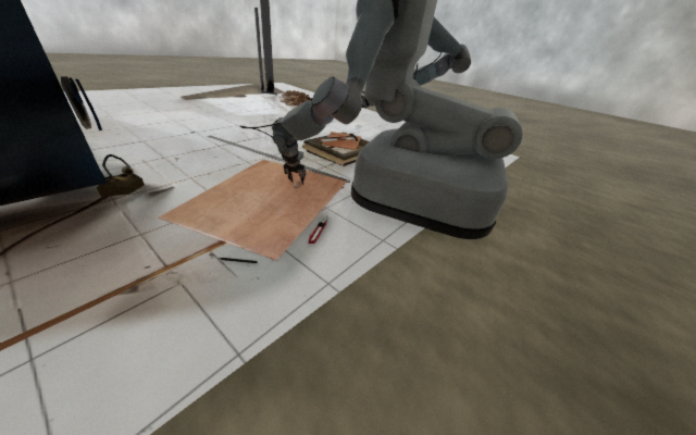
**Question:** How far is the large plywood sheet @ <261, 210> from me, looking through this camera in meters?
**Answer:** Estimated at 1.096 meters.

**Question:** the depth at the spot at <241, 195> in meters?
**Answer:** 1.177 meters.

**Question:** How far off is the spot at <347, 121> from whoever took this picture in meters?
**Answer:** That's 0.753 meters.

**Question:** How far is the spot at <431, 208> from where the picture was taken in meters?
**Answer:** Depth: 0.976 meters.

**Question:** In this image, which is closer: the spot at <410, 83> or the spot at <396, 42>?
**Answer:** The nearer one is the spot at <396, 42>.

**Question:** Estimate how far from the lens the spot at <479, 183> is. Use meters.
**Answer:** Estimated at 0.917 meters.

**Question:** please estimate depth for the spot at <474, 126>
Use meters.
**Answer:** Maybe 0.971 meters.

